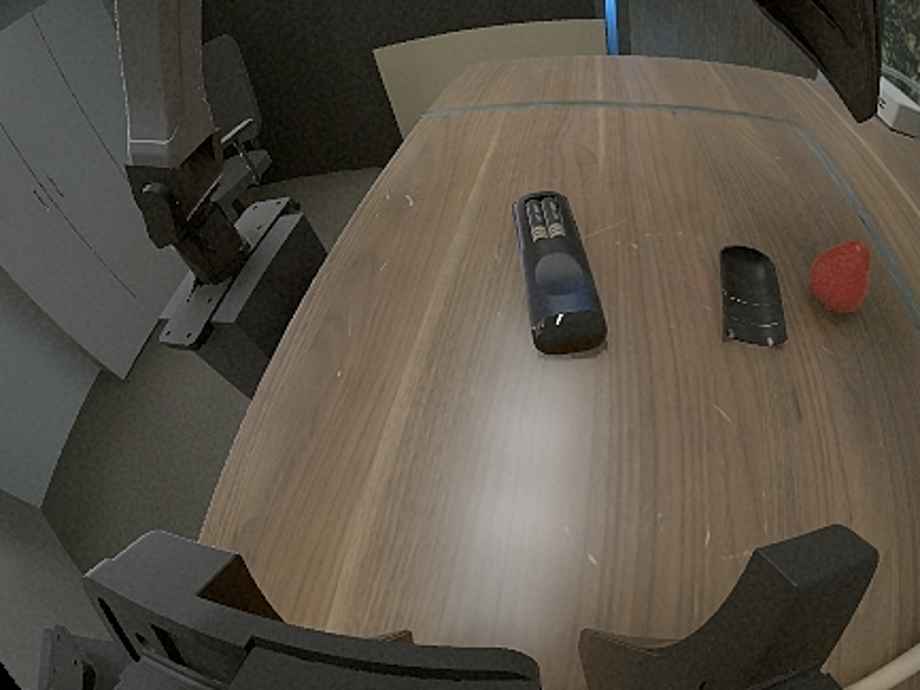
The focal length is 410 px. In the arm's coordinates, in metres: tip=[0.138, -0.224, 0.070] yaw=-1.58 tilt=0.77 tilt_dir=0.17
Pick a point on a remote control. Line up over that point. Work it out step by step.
Remote control: at (549, 270)
Going straight down, the gripper lands at: (505, 635)
Gap right in the picture ≈ 0.030 m
Gap up in the picture ≈ 0.188 m
Picture right, in the arm's axes = (cos(yaw), sin(yaw)) = (cos(-1.58), sin(-1.58)) = (-0.009, -1.000)
Picture up, in the arm's axes = (-sin(yaw), cos(yaw)) = (1.000, -0.009)
Move = gap right * picture right + gap up * picture up = 0.030 * (-0.009, -1.000) + 0.188 * (1.000, -0.009) = (0.188, -0.032) m
Goal = tip + move = (0.138, -0.224) + (0.188, -0.032) = (0.326, -0.256) m
Length of the move = sqrt(0.188^2 + (-0.032)^2) = 0.191 m
Lined up before the move (within 0.02 m)? 0.191 >= 0.02, so no
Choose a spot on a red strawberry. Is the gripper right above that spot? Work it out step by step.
Red strawberry: at (840, 279)
Going straight down, the gripper lands at: (505, 635)
Gap right in the picture ≈ 0.209 m
Gap up in the picture ≈ 0.152 m
Picture right, in the arm's axes = (cos(yaw), sin(yaw)) = (cos(-1.58), sin(-1.58)) = (-0.009, -1.000)
Picture up, in the arm's axes = (-sin(yaw), cos(yaw)) = (1.000, -0.009)
Move = gap right * picture right + gap up * picture up = 0.209 * (-0.009, -1.000) + 0.152 * (1.000, -0.009) = (0.150, -0.210) m
Goal = tip + move = (0.138, -0.224) + (0.150, -0.210) = (0.288, -0.434) m
Length of the move = sqrt(0.150^2 + (-0.210)^2) = 0.258 m
Lined up (within 0.02 m)? 0.258 >= 0.02, so no
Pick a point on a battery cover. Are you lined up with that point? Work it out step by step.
Battery cover: at (748, 270)
Going straight down, the gripper lands at: (505, 635)
Gap right in the picture ≈ 0.164 m
Gap up in the picture ≈ 0.188 m
Picture right, in the arm's axes = (cos(yaw), sin(yaw)) = (cos(-1.58), sin(-1.58)) = (-0.009, -1.000)
Picture up, in the arm's axes = (-sin(yaw), cos(yaw)) = (1.000, -0.009)
Move = gap right * picture right + gap up * picture up = 0.164 * (-0.009, -1.000) + 0.188 * (1.000, -0.009) = (0.187, -0.166) m
Goal = tip + move = (0.138, -0.224) + (0.187, -0.166) = (0.325, -0.390) m
Length of the move = sqrt(0.187^2 + (-0.166)^2) = 0.250 m
Lined up (within 0.02 m)? 0.250 >= 0.02, so no
